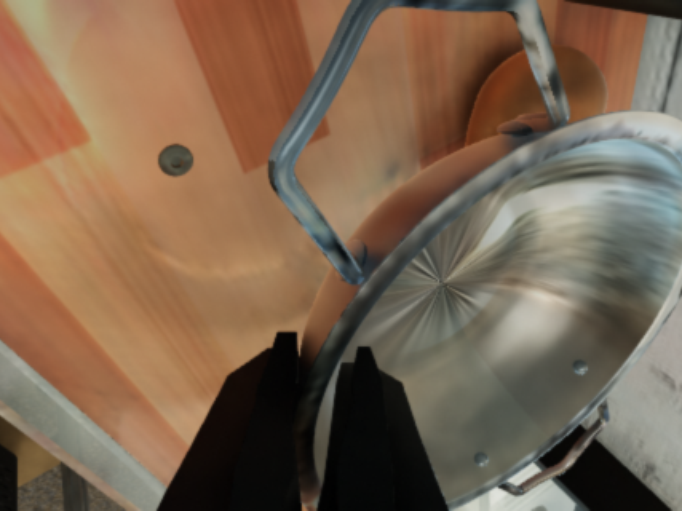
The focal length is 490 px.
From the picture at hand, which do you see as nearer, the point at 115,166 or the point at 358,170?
the point at 115,166

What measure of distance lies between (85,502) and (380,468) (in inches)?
25.96

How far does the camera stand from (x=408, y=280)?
0.361ft

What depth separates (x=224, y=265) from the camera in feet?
0.52

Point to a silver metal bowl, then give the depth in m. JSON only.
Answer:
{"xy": [484, 294], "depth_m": 0.128}

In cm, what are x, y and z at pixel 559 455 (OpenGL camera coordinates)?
(16.6, -15.2, -37.1)

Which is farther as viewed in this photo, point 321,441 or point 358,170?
point 358,170

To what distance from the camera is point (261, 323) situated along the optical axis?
178 mm

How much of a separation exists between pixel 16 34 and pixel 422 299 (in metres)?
0.10

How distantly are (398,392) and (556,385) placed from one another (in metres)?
0.07

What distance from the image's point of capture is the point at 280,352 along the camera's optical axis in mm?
84

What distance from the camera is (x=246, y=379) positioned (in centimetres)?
8.2

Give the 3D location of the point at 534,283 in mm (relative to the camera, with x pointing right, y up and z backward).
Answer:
(52, -7, -131)

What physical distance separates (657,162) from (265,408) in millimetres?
83

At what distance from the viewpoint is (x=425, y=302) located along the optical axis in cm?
11.7

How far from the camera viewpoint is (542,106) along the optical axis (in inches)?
5.78

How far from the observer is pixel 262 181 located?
0.15 m

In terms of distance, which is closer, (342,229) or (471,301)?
(471,301)
